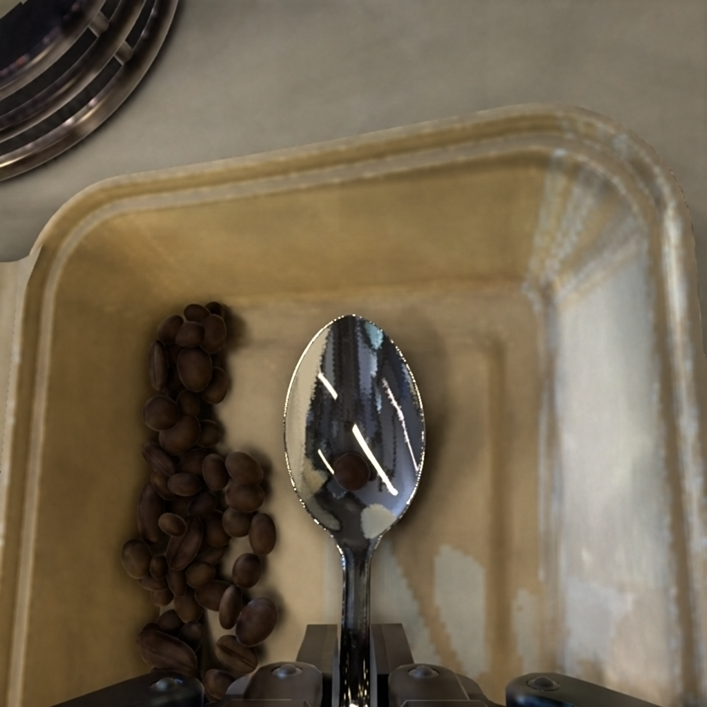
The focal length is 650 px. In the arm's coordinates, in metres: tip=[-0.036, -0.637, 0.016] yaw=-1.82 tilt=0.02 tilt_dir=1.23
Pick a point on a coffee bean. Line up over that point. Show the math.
Coffee bean: pixel (199, 569)
Where the gripper would land: (355, 648)
Offset right in the picture: about -0.043 m
Offset up in the picture: about 0.018 m
Picture right, in the arm's axes = (cos(yaw), sin(yaw)) = (cos(-1.82), sin(-1.82)) = (-0.247, -0.969)
Picture up, in the arm's axes = (-sin(yaw), cos(yaw)) = (0.969, -0.247)
Move = offset right * picture right + offset up * picture up = -0.043 * (-0.247, -0.969) + 0.018 * (0.969, -0.247) = (0.028, 0.037) m
New position = tip + move = (-0.036, -0.637) + (0.028, 0.037) = (-0.008, -0.600) m
Length of the move = sqrt(0.028^2 + 0.037^2) = 0.046 m
Lined up to begin with (within 0.02 m)? 0.046 >= 0.02, so no
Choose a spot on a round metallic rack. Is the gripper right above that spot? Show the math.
Round metallic rack: pixel (32, 46)
Where the gripper would land: (355, 648)
Offset right in the picture: about -0.092 m
Offset up in the picture: about 0.164 m
Picture right, in the arm's axes = (cos(yaw), sin(yaw)) = (cos(-1.82), sin(-1.82)) = (-0.247, -0.969)
Picture up, in the arm's axes = (-sin(yaw), cos(yaw)) = (0.969, -0.247)
Move = offset right * picture right + offset up * picture up = -0.092 * (-0.247, -0.969) + 0.164 * (0.969, -0.247) = (0.182, 0.049) m
New position = tip + move = (-0.036, -0.637) + (0.182, 0.049) = (0.146, -0.588) m
Length of the move = sqrt(0.182^2 + 0.049^2) = 0.188 m
Lined up (within 0.02 m)? 0.188 >= 0.02, so no
